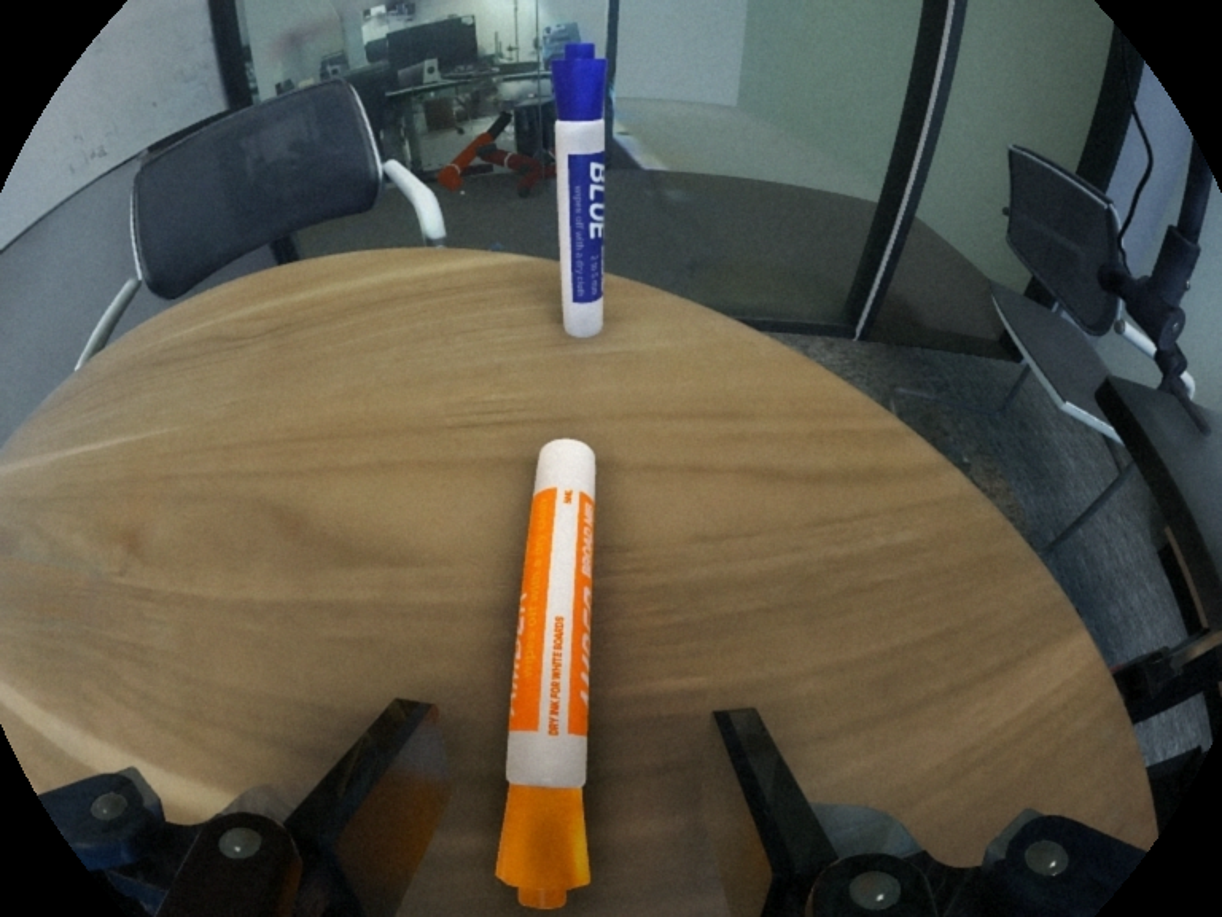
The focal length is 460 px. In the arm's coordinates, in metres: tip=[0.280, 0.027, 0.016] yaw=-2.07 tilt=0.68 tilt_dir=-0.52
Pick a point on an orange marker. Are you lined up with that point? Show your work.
Orange marker: pixel (567, 494)
Going straight down, the gripper lands at: (578, 756)
Gap right in the picture ≈ -0.004 m
Gap up in the picture ≈ 0.065 m
Picture right, in the arm's axes = (cos(yaw), sin(yaw)) = (cos(-2.07), sin(-2.07)) = (-0.479, -0.878)
Picture up, in the arm's axes = (-sin(yaw), cos(yaw)) = (0.878, -0.479)
Move = gap right × picture right + gap up × picture up = -0.004 × (-0.479, -0.878) + 0.065 × (0.878, -0.479) = (0.059, -0.028) m
Target = tip + move = (0.280, 0.027) + (0.059, -0.028) = (0.339, -0.001) m
Length of the move = √(0.059² + (-0.028)²) = 0.065 m
Lined up (within 0.02 m)? 0.065 ≥ 0.02, so no
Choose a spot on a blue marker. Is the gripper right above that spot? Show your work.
Blue marker: pixel (573, 233)
Going straight down, the gripper lands at: (578, 756)
Gap right in the picture ≈ -0.007 m
Gap up in the picture ≈ 0.159 m
Picture right, in the arm's axes = (cos(yaw), sin(yaw)) = (cos(-2.07), sin(-2.07)) = (-0.479, -0.878)
Picture up, in the arm's axes = (-sin(yaw), cos(yaw)) = (0.878, -0.479)
Move = gap right × picture right + gap up × picture up = -0.007 × (-0.479, -0.878) + 0.159 × (0.878, -0.479) = (0.143, -0.070) m
Target = tip + move = (0.280, 0.027) + (0.143, -0.070) = (0.423, -0.043) m
Length of the move = √(0.143² + (-0.070)²) = 0.159 m
Lined up (within 0.02 m)? 0.159 ≥ 0.02, so no
